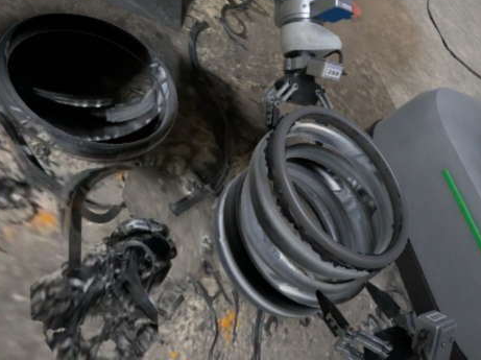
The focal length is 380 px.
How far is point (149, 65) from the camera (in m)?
0.671
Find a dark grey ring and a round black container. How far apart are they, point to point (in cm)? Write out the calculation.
Dark grey ring: at (328, 252), depth ≈ 45.5 cm
Round black container: at (61, 19), depth ≈ 59.0 cm
Difference in the image plane ≈ 51.6 cm
Depth difference = 59.0 - 45.5 = 13.5 cm
Straight-line distance = √(difference in the image plane² + depth difference²) = √(51.6² + 13.5²) = 53.3 cm
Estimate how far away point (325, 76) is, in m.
0.562
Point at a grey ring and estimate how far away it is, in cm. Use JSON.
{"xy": [275, 259], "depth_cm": 47.6}
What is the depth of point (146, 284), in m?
0.491
